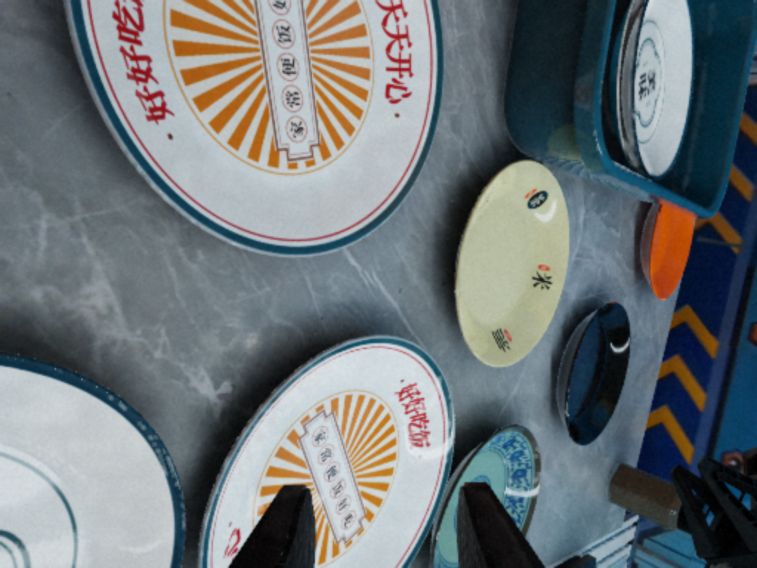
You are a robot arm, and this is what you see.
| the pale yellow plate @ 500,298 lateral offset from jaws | Right 9.0 cm. |
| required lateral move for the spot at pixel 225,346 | Left. |
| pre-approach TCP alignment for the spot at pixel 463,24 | Right 5.0 cm, then up 7.0 cm. |
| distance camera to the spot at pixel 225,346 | 23.1 cm. |
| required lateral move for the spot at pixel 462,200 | Right. |
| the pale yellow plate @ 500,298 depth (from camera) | 38.0 cm. |
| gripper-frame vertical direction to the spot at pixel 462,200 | Down. |
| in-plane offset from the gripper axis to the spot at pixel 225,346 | Left 7.2 cm, then down 5.3 cm. |
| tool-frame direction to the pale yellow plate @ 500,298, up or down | Down. |
